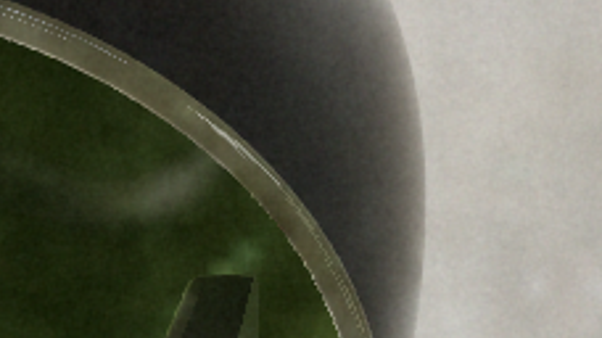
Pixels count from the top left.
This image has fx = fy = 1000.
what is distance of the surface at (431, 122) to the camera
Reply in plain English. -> The estimated depth of the surface at (431, 122) from the camera is 0.375 m.
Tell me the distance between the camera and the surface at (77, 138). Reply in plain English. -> The z-distance from the camera to the surface at (77, 138) is 0.194 m.
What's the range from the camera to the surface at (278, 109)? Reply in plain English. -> In this image, the depth of the surface at (278, 109) is roughly 0.083 m.
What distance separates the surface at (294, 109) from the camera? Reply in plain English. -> In camera coordinates, the surface at (294, 109) has a depth of 0.085 m.
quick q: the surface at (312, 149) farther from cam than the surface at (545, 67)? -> no
